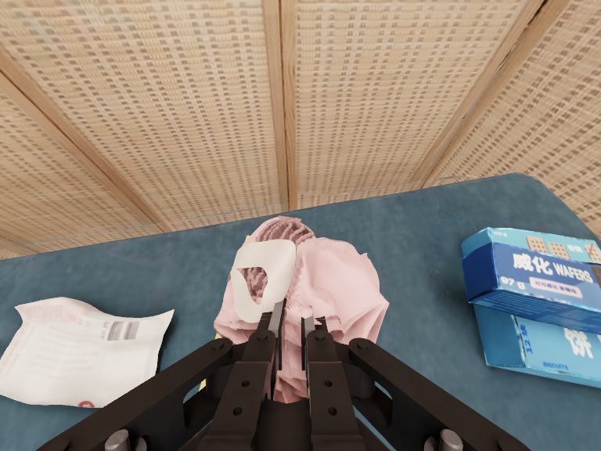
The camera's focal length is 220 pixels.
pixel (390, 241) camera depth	335 mm
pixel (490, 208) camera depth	371 mm
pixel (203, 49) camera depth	418 mm
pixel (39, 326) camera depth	240 mm
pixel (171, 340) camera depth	261 mm
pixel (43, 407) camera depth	227 mm
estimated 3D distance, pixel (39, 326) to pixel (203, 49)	484 mm
